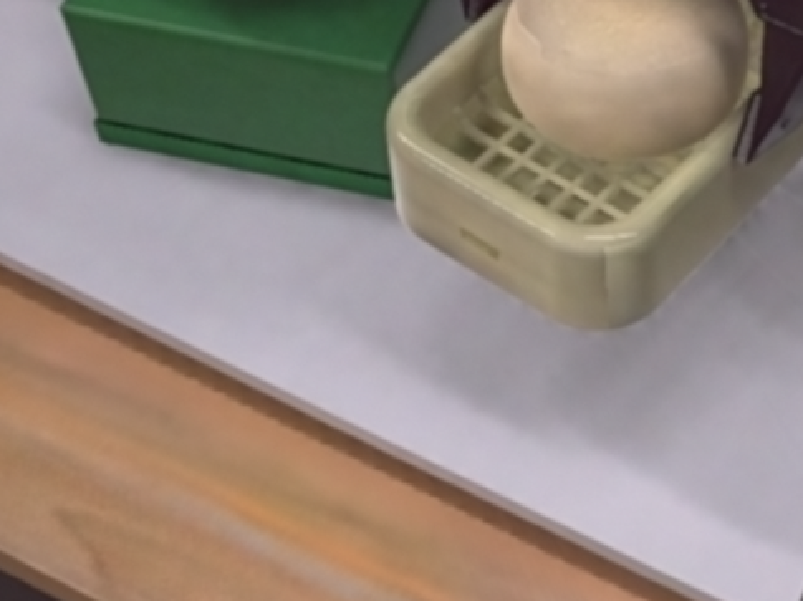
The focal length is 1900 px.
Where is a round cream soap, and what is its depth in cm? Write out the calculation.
Position in the image: (620, 67)
Edges: (502, 49), (750, 49)
Size in the image = 750 − 502 = 248 px
Actual size ≈ 6.6 cm
Distance from the camera = focal length × actual size / size in the image = 1900 × 6.6 / 248 = 50.6 cm
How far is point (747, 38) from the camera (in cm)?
50.6
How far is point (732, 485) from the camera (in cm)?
55.1
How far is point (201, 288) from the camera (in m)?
0.599
